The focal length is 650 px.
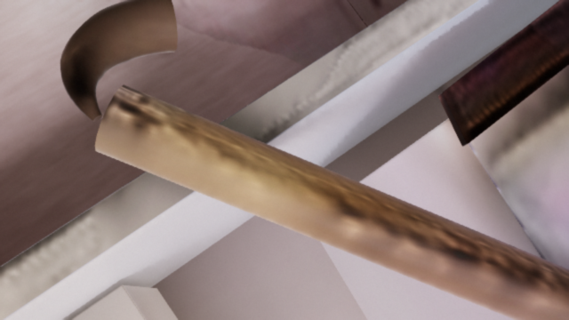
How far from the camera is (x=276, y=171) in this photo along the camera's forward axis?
0.24m

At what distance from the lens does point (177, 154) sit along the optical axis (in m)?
0.24

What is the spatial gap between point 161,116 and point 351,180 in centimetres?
7.6

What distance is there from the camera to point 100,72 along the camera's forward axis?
243 mm

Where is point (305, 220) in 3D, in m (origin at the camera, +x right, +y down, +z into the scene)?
(0.008, 0.022, 0.244)

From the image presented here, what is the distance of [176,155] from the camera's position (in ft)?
0.79

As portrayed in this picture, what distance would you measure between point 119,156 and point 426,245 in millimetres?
120

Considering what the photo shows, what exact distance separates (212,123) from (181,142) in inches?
0.65

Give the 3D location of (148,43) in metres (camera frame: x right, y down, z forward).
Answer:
(-0.053, -0.046, 0.256)

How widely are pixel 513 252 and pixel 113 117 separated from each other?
160 mm

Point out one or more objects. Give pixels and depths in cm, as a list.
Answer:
- long brown strip (432, 237): 24.6 cm

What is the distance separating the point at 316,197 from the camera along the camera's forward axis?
0.797 feet

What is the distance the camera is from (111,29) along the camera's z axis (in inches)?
9.68

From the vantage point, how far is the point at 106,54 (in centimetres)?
24.4

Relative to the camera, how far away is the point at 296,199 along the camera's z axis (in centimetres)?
24.2
